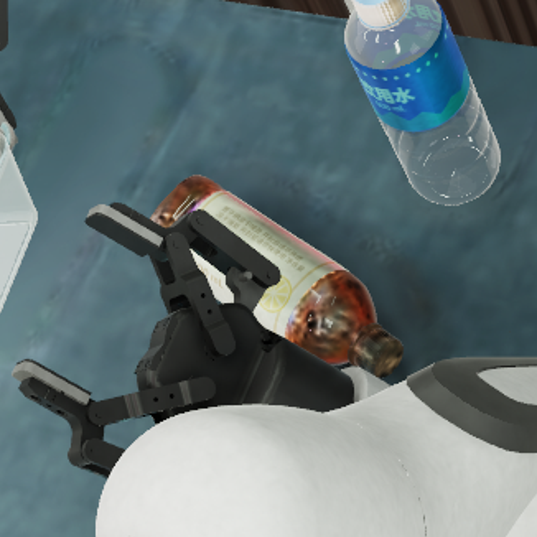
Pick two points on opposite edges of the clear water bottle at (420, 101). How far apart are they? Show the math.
Actual span ≈ 6.1 cm
Edges: (379, 119), (470, 80)
Span in the image = sqrt((470 - 379)^2 + (119 - 80)^2) = 99 px
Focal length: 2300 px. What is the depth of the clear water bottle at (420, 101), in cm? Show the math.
Depth = focal length * actual span / span in the image = 2300 * 6.1 / 99 = 141.7 cm
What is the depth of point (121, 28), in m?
1.690
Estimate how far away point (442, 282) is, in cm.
148.3
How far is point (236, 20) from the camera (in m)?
1.651
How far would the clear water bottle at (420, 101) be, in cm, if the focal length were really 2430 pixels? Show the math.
Depth = focal length * actual span / span in the image = 2430 * 6.1 / 99 = 149.7 cm
